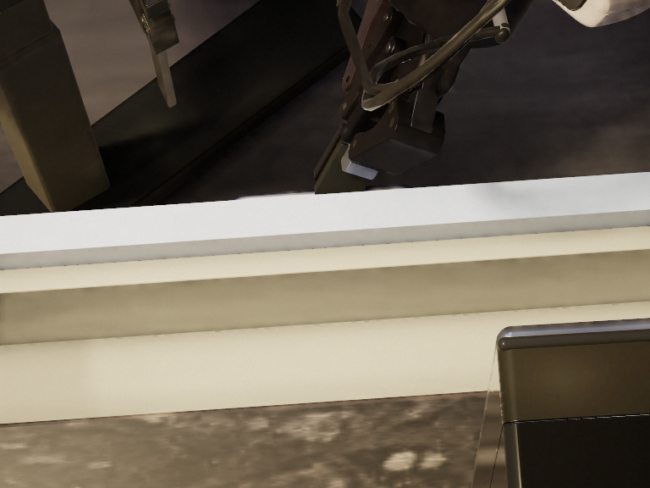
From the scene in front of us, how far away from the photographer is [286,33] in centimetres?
208.3

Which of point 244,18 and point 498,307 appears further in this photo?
point 244,18

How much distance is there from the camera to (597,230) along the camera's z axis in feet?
4.163

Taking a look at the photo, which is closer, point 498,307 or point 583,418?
point 583,418

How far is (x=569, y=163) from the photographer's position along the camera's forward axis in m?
2.108

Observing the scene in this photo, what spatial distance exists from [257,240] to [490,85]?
0.903m

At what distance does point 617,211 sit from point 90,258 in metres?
0.256

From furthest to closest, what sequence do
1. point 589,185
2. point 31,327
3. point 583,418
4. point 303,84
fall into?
1. point 303,84
2. point 31,327
3. point 589,185
4. point 583,418

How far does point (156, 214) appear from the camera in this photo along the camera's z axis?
4.098ft

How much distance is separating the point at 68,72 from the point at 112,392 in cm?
48.2

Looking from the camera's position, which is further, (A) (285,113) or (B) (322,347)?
(A) (285,113)

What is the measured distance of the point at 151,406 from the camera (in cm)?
135.1

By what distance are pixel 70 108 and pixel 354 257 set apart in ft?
2.040

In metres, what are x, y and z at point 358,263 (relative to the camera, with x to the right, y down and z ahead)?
(0.016, 0.010, 1.267)

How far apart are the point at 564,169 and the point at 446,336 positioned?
2.518ft

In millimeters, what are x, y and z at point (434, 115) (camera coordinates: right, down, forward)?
(53, -62, 1250)

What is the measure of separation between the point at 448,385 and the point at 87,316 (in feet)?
0.626

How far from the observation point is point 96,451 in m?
1.172

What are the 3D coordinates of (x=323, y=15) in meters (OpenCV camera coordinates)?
(-0.001, -0.183, 2.087)

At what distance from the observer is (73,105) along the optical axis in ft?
6.061

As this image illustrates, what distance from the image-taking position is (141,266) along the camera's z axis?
1269mm

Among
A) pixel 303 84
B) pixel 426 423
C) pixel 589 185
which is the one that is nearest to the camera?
pixel 426 423

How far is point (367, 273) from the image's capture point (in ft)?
4.183
